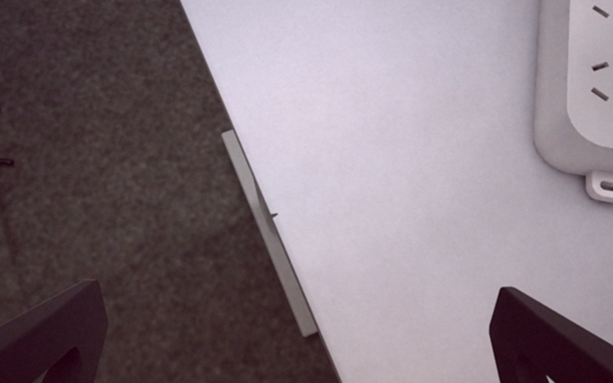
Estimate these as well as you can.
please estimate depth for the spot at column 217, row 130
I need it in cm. About 93.7 cm.
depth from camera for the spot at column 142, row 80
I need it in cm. About 96.5 cm.
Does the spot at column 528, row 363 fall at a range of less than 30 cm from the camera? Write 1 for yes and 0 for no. 1
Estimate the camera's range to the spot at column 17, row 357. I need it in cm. About 8.1 cm.
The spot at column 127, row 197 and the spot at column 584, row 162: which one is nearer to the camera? The spot at column 584, row 162.
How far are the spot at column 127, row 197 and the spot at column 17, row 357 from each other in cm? About 85.7 cm.
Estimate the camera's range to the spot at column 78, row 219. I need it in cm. About 87.9 cm.
